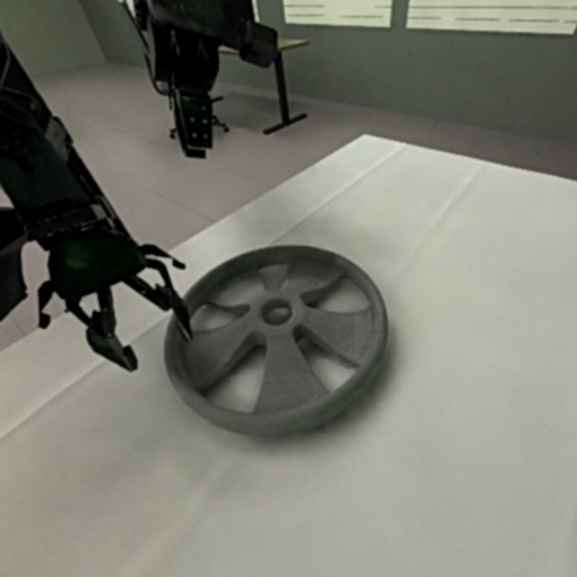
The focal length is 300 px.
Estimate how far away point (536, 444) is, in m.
0.318
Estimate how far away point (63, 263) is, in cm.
24.6
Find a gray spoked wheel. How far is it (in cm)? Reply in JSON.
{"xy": [338, 333], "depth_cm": 39.7}
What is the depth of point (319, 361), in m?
0.395
